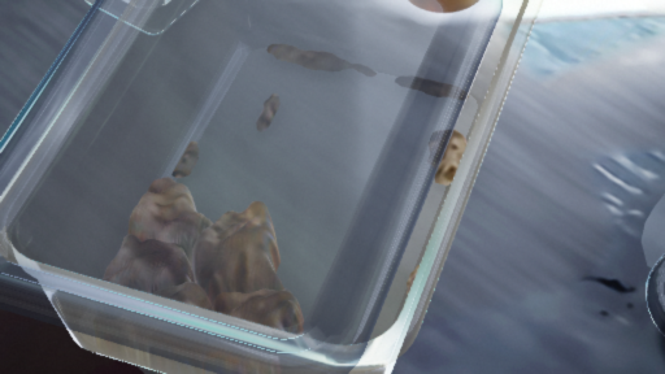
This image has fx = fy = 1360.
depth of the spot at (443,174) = 66.8 cm
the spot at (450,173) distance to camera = 66.9 cm
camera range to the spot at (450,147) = 67.7 cm
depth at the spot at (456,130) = 69.0 cm
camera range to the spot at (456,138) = 68.3 cm
